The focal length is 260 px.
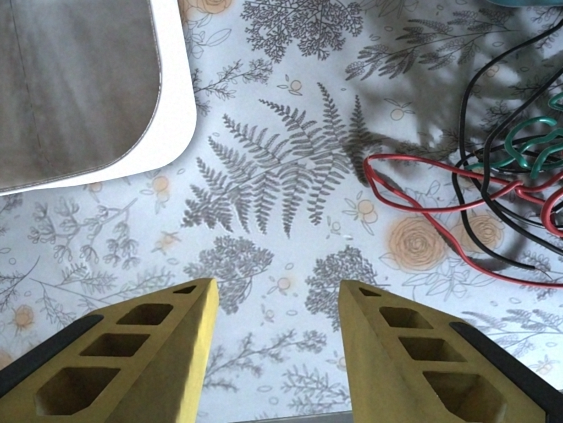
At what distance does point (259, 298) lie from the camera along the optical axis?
0.646ft

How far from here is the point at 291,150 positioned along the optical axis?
189 millimetres

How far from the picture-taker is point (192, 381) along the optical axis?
0.074 metres

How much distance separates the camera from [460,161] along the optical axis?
17.2cm

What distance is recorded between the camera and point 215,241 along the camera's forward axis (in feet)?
0.653

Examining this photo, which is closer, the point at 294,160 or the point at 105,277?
the point at 294,160

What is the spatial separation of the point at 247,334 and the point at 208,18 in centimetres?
23.7

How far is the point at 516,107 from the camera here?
171mm

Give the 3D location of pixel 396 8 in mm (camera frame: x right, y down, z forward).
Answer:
(78, -138, 177)

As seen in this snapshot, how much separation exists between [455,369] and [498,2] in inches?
8.63

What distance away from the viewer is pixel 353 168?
0.607 ft

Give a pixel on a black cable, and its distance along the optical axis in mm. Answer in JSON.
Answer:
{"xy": [556, 75], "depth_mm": 165}

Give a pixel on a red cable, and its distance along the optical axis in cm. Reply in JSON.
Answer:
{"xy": [551, 200], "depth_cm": 12.7}

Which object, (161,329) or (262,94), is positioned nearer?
(161,329)

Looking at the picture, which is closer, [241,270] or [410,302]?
[410,302]

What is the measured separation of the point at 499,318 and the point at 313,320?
0.414 ft

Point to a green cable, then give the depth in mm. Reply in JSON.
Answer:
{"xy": [525, 123], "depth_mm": 150}

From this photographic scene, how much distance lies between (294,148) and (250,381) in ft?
0.590

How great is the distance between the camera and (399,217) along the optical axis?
0.599 feet

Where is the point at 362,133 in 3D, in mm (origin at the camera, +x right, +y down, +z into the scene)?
(57, -55, 183)
